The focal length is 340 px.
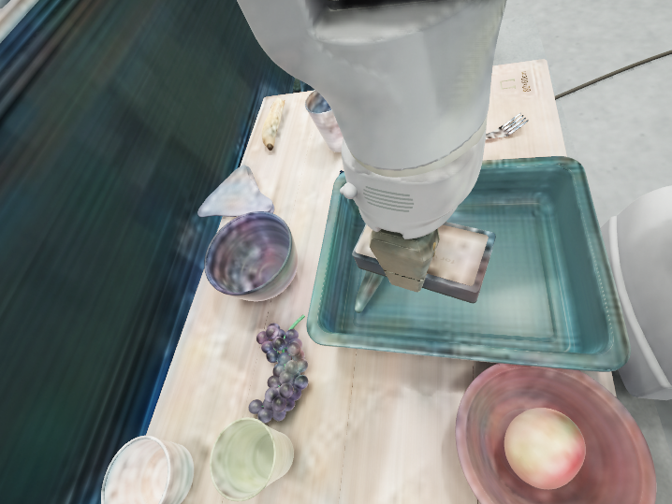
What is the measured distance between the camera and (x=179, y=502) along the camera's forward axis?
0.43 metres

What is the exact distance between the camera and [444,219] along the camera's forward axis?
22.0 cm

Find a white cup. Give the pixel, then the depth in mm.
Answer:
(154, 491), 455 mm

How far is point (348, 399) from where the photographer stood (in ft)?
1.47

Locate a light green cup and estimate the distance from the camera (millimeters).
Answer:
(234,465), 400 millimeters

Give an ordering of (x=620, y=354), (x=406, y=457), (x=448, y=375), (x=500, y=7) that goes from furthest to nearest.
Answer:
(x=448, y=375), (x=406, y=457), (x=620, y=354), (x=500, y=7)

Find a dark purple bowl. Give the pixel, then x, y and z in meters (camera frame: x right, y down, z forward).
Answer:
[260,255], at (-0.127, 0.007, 0.580)

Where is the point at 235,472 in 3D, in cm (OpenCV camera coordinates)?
(-11.5, 25.4, 39.5)

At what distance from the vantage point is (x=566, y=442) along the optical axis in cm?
30.7

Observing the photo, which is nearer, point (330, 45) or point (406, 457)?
point (330, 45)

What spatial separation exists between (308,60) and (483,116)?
0.309 ft

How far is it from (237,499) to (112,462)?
0.633ft

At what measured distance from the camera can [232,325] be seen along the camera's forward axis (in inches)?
21.54

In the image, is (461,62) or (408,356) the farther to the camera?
(408,356)

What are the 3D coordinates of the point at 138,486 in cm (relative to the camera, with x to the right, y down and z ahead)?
(-26.0, 30.8, 45.2)

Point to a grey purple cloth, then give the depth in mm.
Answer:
[230, 202], 668 mm

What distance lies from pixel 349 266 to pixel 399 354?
0.15 metres

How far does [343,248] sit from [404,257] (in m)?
0.27

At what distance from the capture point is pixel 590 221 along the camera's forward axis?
403 millimetres

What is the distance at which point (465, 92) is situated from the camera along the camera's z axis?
0.15 m

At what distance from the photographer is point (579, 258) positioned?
0.41 m
